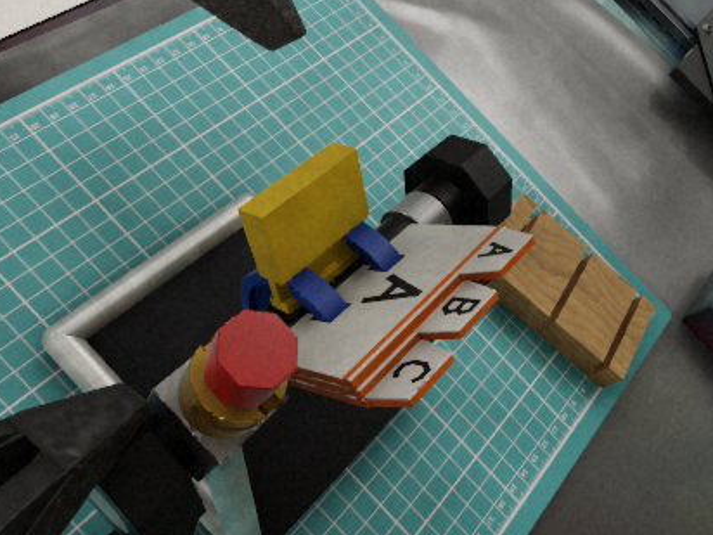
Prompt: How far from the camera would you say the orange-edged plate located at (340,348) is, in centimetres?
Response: 19.4

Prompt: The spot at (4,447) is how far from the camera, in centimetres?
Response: 16.8

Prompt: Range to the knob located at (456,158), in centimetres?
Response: 26.1

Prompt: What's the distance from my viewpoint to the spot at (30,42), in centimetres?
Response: 34.0

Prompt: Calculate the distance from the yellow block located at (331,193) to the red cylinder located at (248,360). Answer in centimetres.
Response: 7.1

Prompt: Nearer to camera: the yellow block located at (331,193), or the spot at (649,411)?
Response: yellow block located at (331,193)

